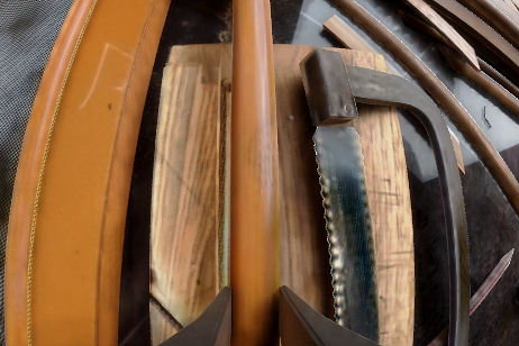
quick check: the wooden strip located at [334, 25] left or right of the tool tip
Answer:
right
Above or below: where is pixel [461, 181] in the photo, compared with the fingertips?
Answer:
above
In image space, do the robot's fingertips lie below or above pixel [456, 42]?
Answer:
below
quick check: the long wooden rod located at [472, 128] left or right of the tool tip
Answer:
right
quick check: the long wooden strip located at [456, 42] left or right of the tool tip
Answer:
right
